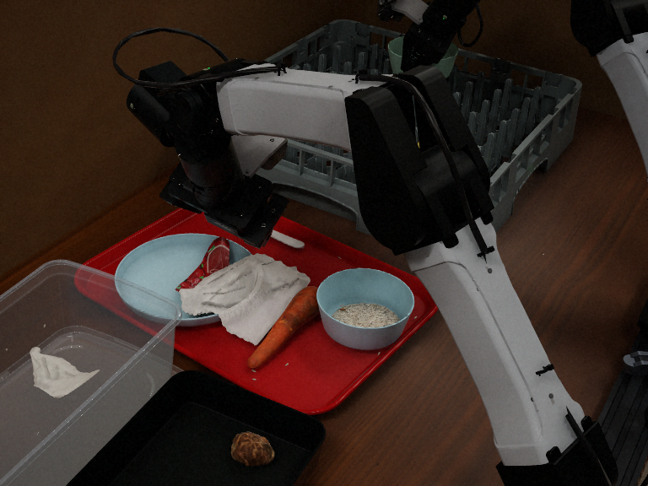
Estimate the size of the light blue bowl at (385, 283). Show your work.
Physical span ≈ 11.8 cm
Edges: (318, 309), (412, 309)
Span in the image = 412 - 318 = 94 px
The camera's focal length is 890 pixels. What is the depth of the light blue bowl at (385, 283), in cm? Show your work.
Depth = focal length · physical span / span in the image = 890 · 11.8 / 94 = 111.7 cm
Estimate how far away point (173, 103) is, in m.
0.84
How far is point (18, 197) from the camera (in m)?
1.15
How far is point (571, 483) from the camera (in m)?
0.70
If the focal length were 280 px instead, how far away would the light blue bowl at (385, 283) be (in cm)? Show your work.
Depth = focal length · physical span / span in the image = 280 · 11.8 / 94 = 35.1 cm
